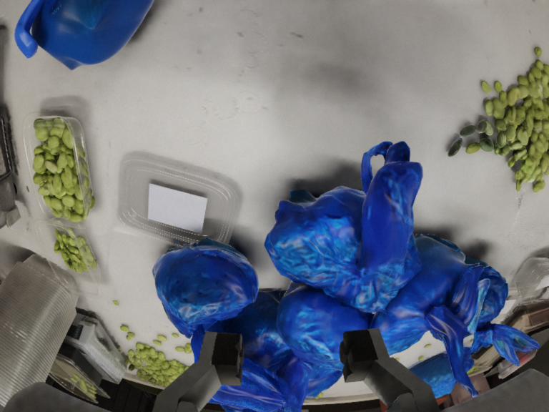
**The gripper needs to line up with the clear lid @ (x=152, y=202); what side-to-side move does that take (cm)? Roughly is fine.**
It comes to 17cm to the left.

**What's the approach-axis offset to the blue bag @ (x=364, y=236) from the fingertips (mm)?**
100mm forward.

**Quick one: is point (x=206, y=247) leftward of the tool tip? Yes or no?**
yes

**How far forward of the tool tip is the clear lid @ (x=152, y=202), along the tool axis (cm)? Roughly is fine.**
22cm more.

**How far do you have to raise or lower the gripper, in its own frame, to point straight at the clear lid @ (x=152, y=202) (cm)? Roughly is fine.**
It's 3cm down in the gripper's frame.

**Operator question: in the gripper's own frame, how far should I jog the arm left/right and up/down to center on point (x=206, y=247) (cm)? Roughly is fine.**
Move 9cm to the left and 8cm down.

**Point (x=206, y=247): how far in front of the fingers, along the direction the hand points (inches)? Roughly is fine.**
Around 8in forward.

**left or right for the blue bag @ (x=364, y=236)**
right

